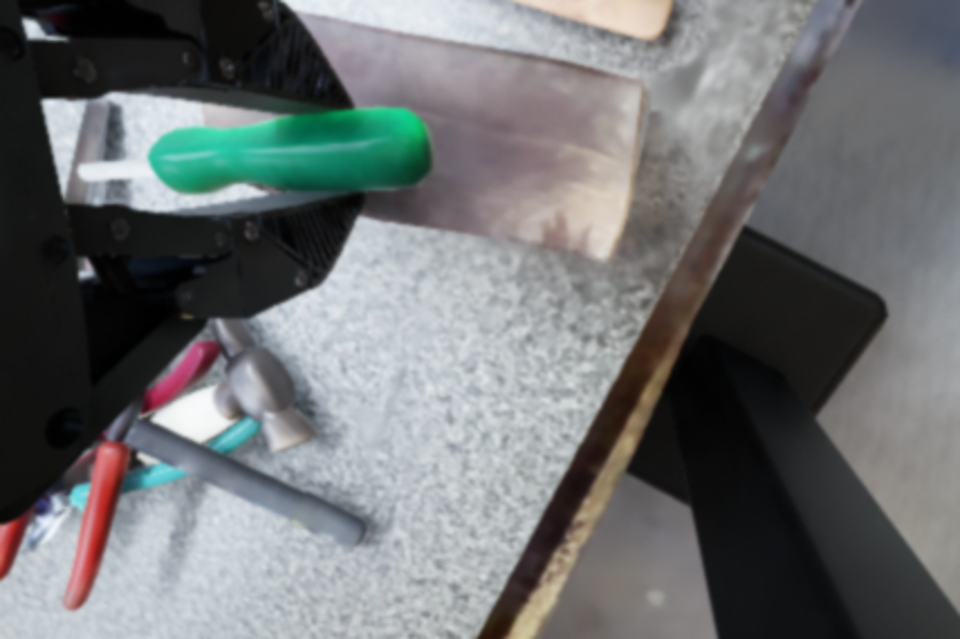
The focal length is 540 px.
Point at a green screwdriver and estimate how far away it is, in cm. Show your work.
Location: (290, 155)
Opposite edges: (148, 154), (432, 147)
Apparent size = √((432 - 148)² + (154 - 147)²) = 284 px
Actual size ≈ 9.5 cm
Distance = focal length · actual size / apparent size = 540 · 9.5 / 284 = 18.1 cm
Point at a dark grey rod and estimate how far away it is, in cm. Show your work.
Location: (155, 445)
Opposite edges: (132, 428), (363, 536)
Apparent size = √((363 - 132)² + (536 - 428)²) = 255 px
Actual size ≈ 14.0 cm
Distance = focal length · actual size / apparent size = 540 · 14.0 / 255 = 29.6 cm
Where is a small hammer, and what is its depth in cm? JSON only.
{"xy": [252, 386], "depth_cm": 29.7}
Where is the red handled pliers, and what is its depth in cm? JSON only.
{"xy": [178, 386], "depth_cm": 29.8}
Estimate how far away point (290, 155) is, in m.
0.168
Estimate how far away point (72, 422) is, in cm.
7.1
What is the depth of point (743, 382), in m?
0.859
